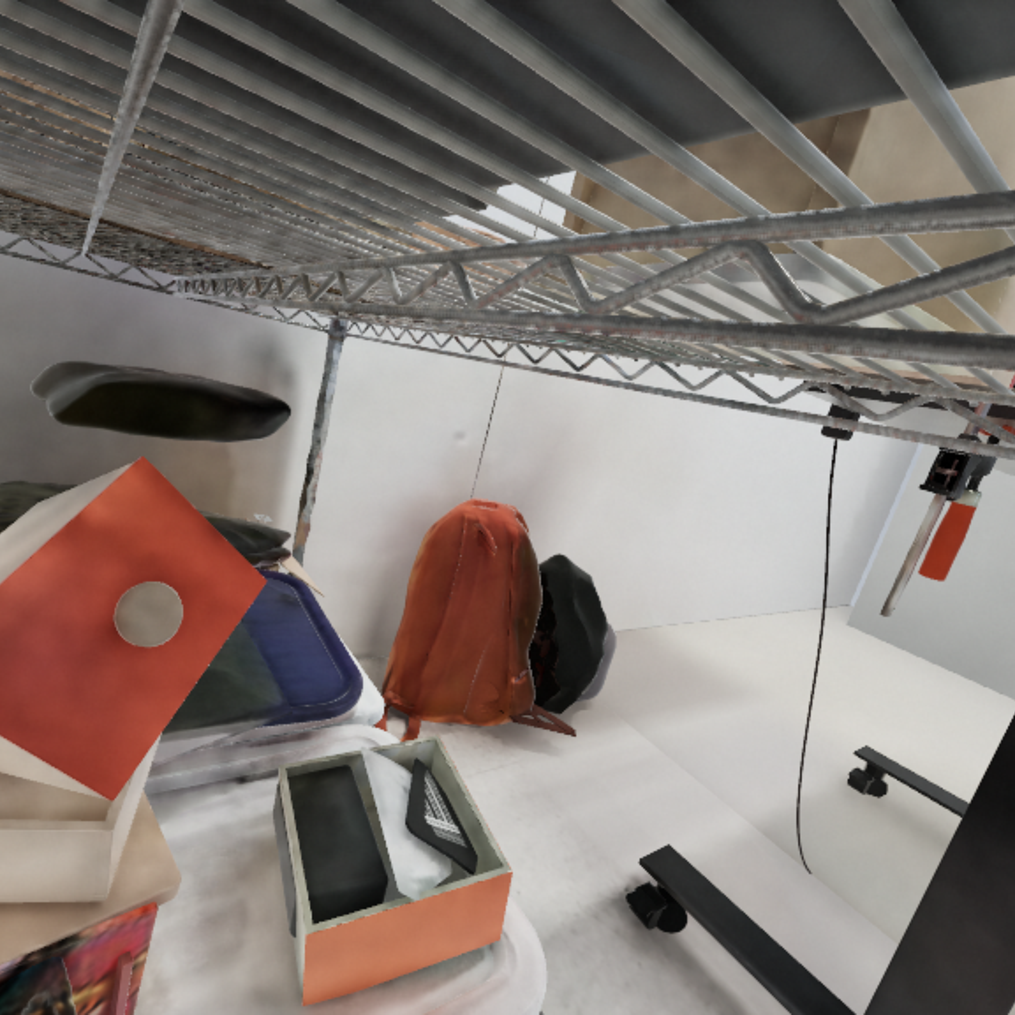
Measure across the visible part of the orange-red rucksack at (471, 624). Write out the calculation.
Physical size ≈ 45.7 cm
Edge pixels: (468, 500), (475, 724)
Size in the image = √((475 - 468)² + (724 - 500)²) = 224 px
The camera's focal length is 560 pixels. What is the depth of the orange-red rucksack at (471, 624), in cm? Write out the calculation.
Distance = focal length · physical size / size in the image = 560 · 45.7 / 224 = 114.2 cm
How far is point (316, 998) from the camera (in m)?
0.328
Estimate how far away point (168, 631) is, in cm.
23.2
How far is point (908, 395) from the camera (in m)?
0.530
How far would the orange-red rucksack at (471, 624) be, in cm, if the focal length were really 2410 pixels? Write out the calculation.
Distance = focal length · physical size / size in the image = 2410 · 45.7 / 224 = 491.7 cm
